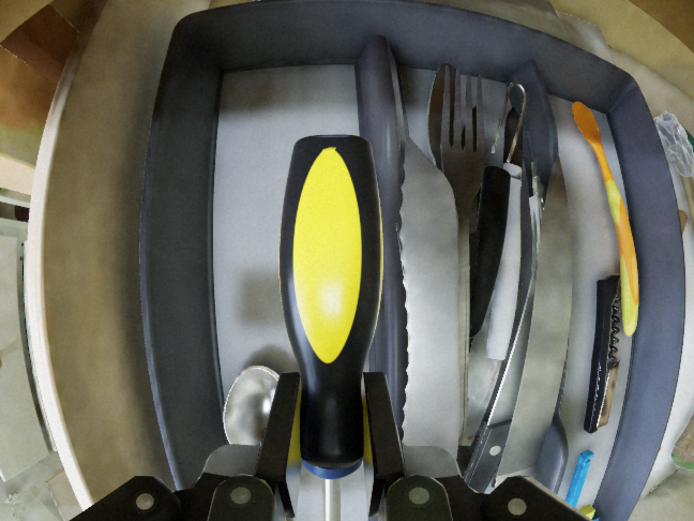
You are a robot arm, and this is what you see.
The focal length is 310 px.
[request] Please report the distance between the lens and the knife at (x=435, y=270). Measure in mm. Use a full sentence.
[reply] In camera coordinates, the knife at (x=435, y=270) has a depth of 128 mm.
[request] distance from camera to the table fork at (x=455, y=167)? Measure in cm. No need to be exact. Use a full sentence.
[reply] Along the camera's viewing axis, the table fork at (x=455, y=167) is 15 cm out.
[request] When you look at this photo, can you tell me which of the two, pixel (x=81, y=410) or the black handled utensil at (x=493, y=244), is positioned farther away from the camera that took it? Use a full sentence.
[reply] In this photo, of pixel (x=81, y=410) and the black handled utensil at (x=493, y=244), the more distant one is the black handled utensil at (x=493, y=244).
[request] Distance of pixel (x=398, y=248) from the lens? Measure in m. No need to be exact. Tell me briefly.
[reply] Pixel (x=398, y=248) is at a depth of 0.15 m.
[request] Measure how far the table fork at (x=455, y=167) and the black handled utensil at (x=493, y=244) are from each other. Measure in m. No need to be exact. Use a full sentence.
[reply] As the crow flies, the table fork at (x=455, y=167) to the black handled utensil at (x=493, y=244) is 0.04 m.
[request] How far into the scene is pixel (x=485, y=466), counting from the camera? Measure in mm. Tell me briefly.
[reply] Pixel (x=485, y=466) is at a depth of 141 mm.
